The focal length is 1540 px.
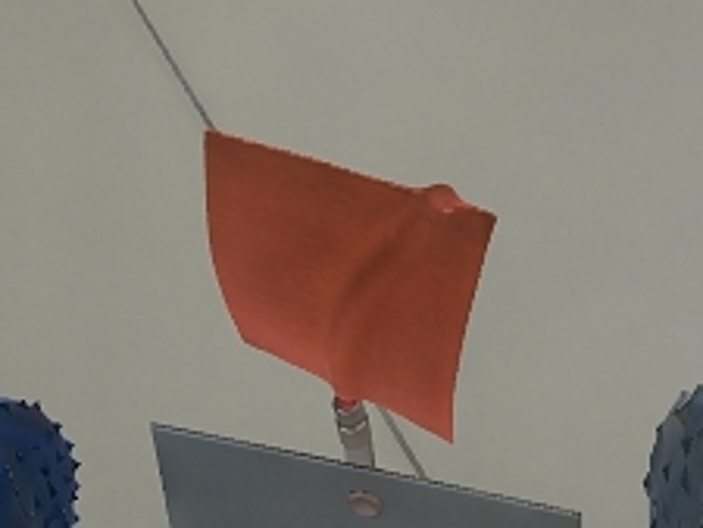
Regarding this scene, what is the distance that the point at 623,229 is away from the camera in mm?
279

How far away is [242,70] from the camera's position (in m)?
0.302

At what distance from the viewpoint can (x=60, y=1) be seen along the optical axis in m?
0.315

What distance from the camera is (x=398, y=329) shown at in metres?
0.115

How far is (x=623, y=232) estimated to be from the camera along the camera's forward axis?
279mm

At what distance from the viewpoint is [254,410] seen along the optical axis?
0.283 m

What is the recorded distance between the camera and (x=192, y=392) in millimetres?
287

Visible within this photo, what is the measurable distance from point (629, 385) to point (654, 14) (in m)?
0.071

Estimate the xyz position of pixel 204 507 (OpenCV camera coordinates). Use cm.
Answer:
(-1.5, 2.5, 15.9)

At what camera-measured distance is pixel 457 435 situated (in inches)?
10.81

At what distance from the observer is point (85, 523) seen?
284mm

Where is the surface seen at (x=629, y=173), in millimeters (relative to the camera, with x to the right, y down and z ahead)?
(51, -17, 281)

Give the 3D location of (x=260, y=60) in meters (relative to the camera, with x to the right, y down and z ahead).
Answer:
(-0.018, -0.040, 0.302)
